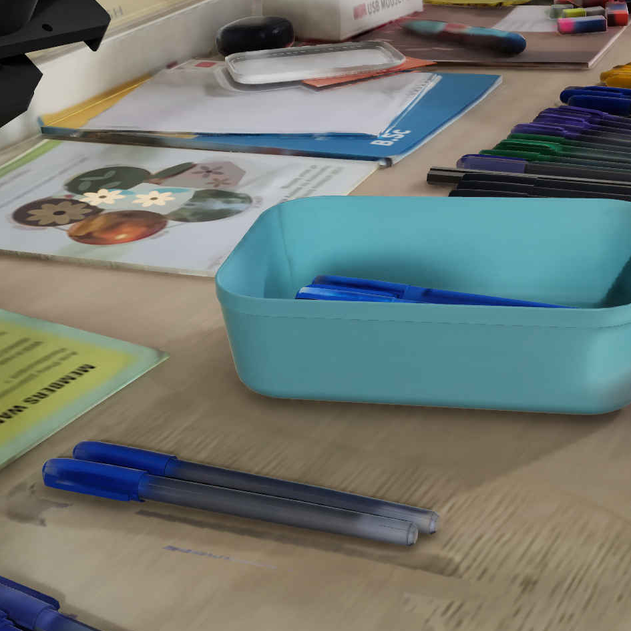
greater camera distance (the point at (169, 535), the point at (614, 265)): The point at (614, 265).
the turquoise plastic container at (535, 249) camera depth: 59.0 centimeters.
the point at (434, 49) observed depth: 104.3 centimeters.
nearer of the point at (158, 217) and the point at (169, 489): The point at (169, 489).
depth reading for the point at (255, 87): 96.4 centimeters.
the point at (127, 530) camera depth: 45.4 centimeters.
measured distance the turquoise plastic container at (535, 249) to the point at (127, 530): 23.7 centimeters.
